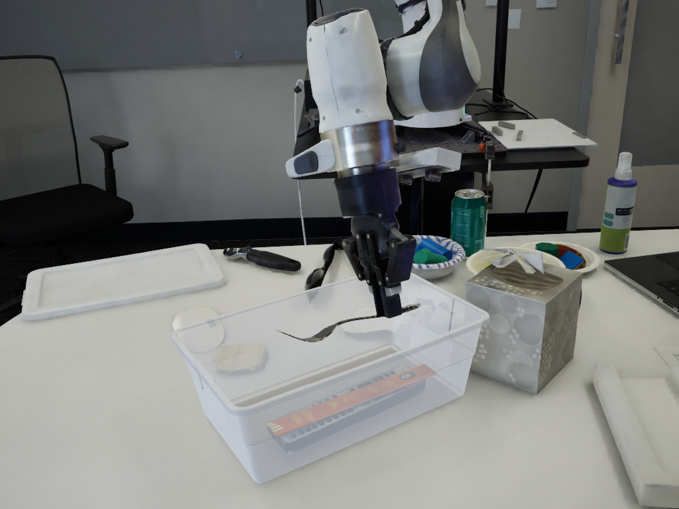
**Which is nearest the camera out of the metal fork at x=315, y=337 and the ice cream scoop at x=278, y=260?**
metal fork

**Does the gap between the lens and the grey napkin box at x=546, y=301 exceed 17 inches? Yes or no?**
Yes.

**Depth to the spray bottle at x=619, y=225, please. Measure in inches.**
47.3

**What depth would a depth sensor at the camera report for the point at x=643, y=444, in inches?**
27.0

